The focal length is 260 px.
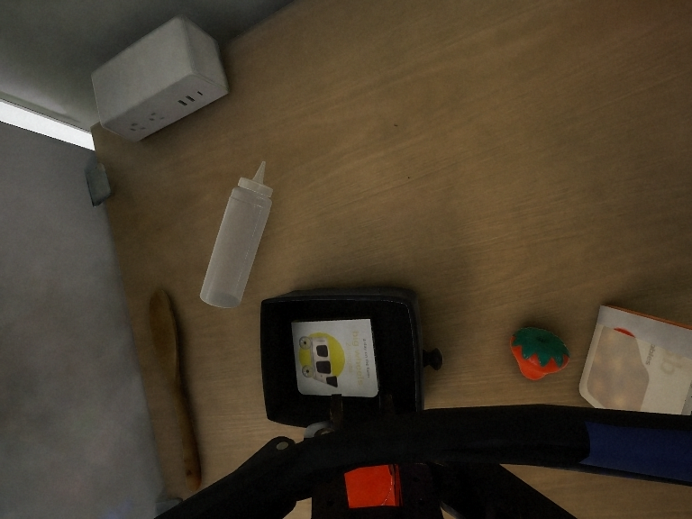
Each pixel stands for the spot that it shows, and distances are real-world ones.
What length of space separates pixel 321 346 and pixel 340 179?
206 millimetres

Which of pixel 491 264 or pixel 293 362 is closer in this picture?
pixel 491 264

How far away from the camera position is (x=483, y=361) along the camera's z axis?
0.944ft

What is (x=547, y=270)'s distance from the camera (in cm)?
27.0

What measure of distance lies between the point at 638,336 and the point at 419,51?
0.345m

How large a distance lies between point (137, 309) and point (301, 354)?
1.013 ft

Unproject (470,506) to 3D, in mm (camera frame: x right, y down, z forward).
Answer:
(52, 103, 111)

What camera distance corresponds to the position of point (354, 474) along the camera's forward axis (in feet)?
1.074

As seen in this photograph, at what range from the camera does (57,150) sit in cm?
43.1

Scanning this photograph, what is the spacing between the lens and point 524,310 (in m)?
0.276

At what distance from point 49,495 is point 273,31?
65.1 centimetres

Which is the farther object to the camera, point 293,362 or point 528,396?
point 293,362

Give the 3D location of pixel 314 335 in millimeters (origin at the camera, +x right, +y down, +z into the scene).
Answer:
(-39, 92, 320)

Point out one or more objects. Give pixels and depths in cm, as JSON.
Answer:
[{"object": "small white book", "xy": [317, 358], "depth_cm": 31.9}, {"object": "white power outlet box", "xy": [145, 83], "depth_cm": 34.5}, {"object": "long wooden utensil", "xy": [160, 346], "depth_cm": 40.2}, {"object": "clear squeeze bottle", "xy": [232, 283], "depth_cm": 33.1}, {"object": "red toy strawberry", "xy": [541, 344], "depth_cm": 24.2}]

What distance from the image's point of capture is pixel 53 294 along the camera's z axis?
0.378 metres

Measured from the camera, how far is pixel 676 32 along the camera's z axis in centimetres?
23.9

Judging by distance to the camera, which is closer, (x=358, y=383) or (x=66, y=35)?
(x=358, y=383)

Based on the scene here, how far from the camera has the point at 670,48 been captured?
0.240 meters
